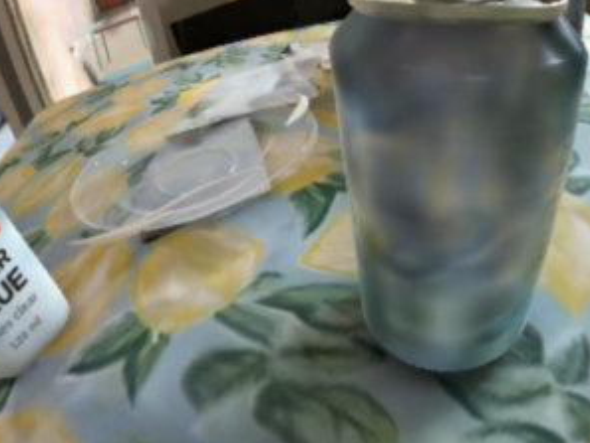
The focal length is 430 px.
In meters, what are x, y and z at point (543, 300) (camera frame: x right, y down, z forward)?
(0.102, 0.033, 0.153)

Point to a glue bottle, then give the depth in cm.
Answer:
(8, 285), 16.1 cm

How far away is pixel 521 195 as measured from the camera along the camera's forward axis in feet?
0.282

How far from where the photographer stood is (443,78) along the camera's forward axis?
0.237 ft

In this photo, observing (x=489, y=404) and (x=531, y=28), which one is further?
(x=489, y=404)

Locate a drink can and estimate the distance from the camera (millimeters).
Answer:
(428, 243), 99 millimeters

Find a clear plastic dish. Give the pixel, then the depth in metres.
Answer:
(155,171), 0.296 metres

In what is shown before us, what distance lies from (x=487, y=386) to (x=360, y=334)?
0.175 feet

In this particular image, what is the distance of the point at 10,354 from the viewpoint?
0.167m

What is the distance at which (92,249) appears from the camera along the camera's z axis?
0.801 ft

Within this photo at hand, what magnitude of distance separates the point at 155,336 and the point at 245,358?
4.7 centimetres

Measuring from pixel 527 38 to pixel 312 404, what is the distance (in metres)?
0.131

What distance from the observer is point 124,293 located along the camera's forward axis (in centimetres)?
20.8

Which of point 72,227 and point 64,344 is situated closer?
point 64,344

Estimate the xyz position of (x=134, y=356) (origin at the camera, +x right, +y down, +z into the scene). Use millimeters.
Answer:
(-73, 59, 174)

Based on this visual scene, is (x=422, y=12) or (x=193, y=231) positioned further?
(x=193, y=231)

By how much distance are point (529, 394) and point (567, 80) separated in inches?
4.25

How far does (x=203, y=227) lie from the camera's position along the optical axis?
9.36 inches

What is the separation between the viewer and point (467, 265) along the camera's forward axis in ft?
0.326

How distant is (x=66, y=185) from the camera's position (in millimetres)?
324
